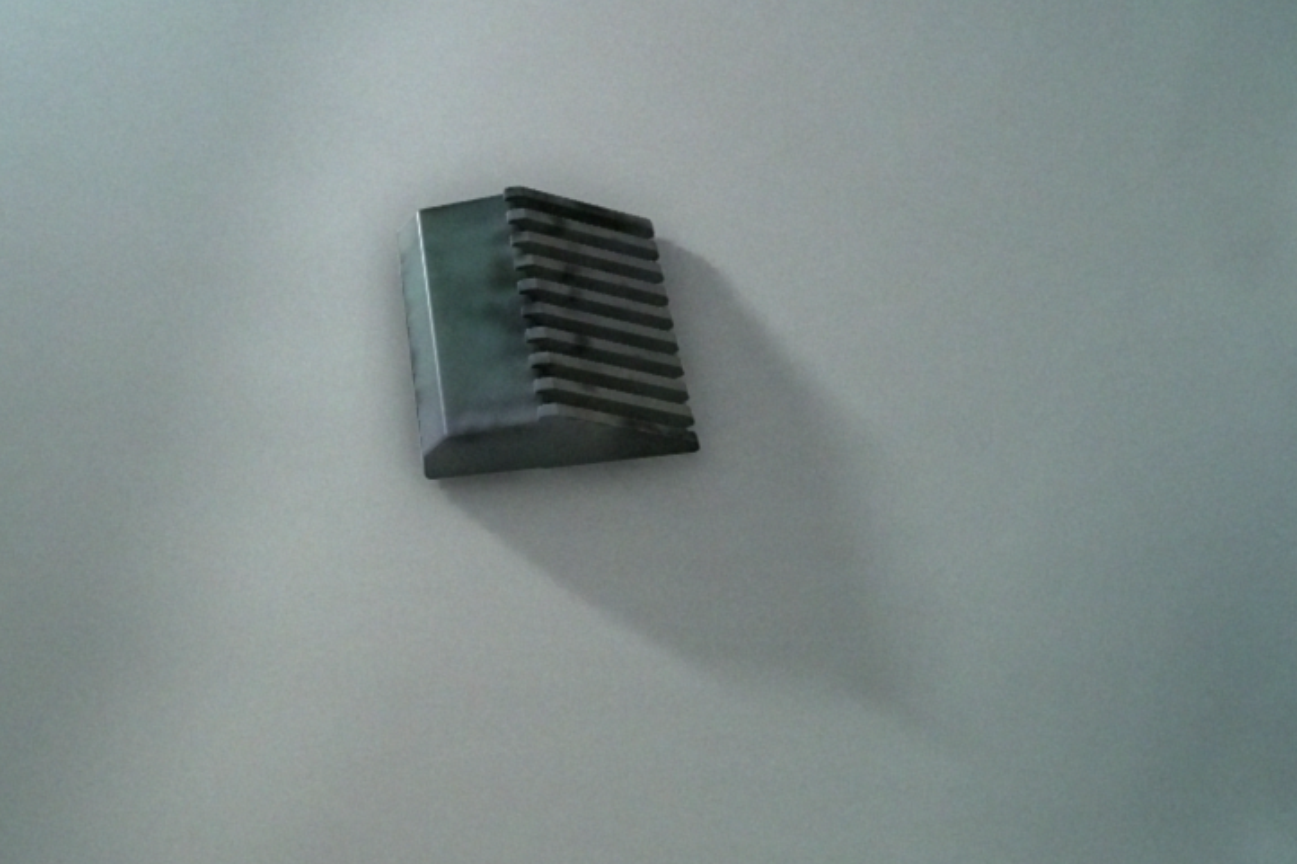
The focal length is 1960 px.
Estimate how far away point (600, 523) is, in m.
0.304
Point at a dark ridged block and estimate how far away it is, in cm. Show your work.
Pixel: (534, 306)
Edges: (407, 341), (669, 311)
Size in pixels = sqrt((669 - 407)^2 + (341 - 311)^2) = 264 px
Real size ≈ 4.4 cm
Depth = focal length * real size / size in pixels = 1960 * 4.4 / 264 = 32.7 cm
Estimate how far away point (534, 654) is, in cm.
29.1
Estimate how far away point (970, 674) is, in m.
0.287
